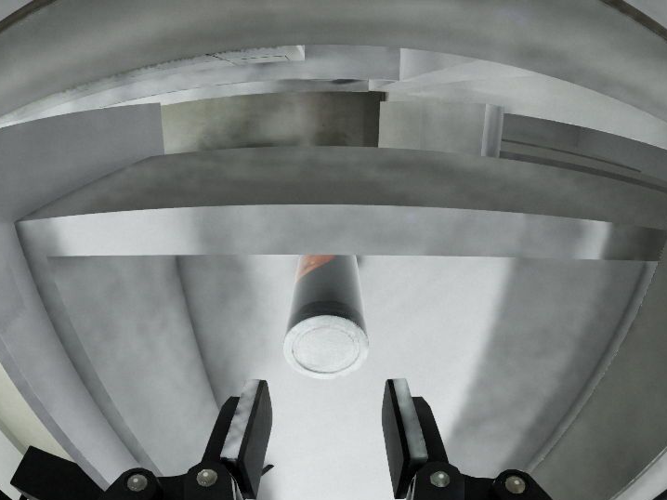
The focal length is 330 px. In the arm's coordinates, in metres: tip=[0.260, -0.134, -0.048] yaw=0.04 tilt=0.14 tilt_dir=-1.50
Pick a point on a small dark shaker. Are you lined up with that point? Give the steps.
Small dark shaker: at (346, 284)
Spot straight below the gripper: (325, 326)
Error right in the picture: about 0.010 m
Error up in the picture: about 0.005 m
Picture right, in the arm's axes = (cos(yaw), sin(yaw)) = (cos(0.04), sin(0.04)) = (0.999, 0.040)
Picture up, in the arm's axes = (-sin(yaw), cos(yaw)) = (-0.040, 0.999)
Move = error right * picture right + error up * picture up = 0.010 * (0.999, 0.040) + 0.005 * (-0.040, 0.999) = (0.010, 0.005) m
New position = tip + move = (0.260, -0.134) + (0.010, 0.005) = (0.270, -0.129) m
Length of the move = sqrt(0.010^2 + 0.005^2) = 0.011 m
Lined up (within 0.02 m)? 0.011 < 0.02, so yes
